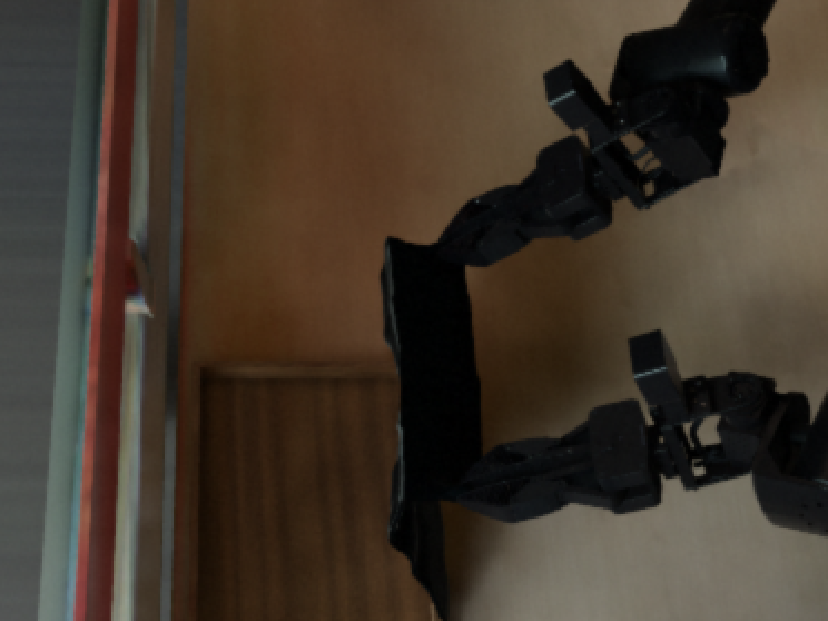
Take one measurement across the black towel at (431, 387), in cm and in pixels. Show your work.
Real size ≈ 35.7 cm
Edge pixels: (428, 244), (438, 618)
Apparent size = √((438 − 428)² + (618 − 244)²) = 374 px
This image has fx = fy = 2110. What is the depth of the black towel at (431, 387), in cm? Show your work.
Distance from the camera = focal length × real size ÷ apparent size = 2110 × 35.7 ÷ 374 = 201.4 cm
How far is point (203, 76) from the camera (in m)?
2.507
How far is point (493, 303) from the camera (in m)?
2.302
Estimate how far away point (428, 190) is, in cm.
240.9
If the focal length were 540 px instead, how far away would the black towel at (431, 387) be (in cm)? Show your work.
Distance from the camera = focal length × real size ÷ apparent size = 540 × 35.7 ÷ 374 = 51.5 cm
